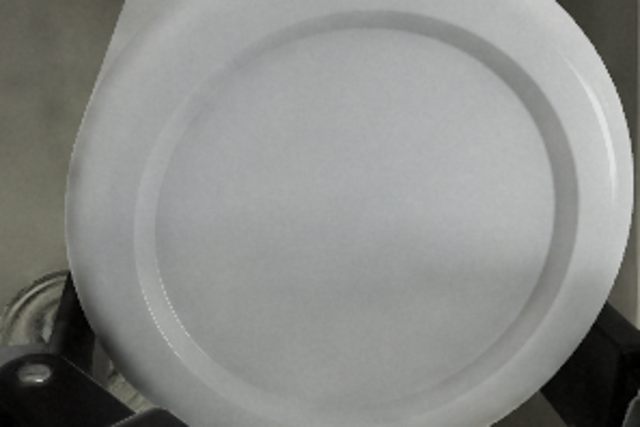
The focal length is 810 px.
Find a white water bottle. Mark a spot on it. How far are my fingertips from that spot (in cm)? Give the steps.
Where the fingertips would meet: pixel (302, 277), depth ≈ 17.2 cm
White water bottle: pixel (261, 124), depth ≈ 12.0 cm
Forward = object depth - fingertip depth = 12.0 - 17.2 = -5.2 cm
Right of the fingertips ≈ -1.2 cm
Down from the fingertips ≈ -3.2 cm
Total distance = √(forward² + right² + down²) = √((-5.2)² + (-1.2)² + (-3.2)²) = 6.2 cm
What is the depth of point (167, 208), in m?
0.123
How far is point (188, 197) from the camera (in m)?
0.122
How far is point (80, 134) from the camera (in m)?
0.121
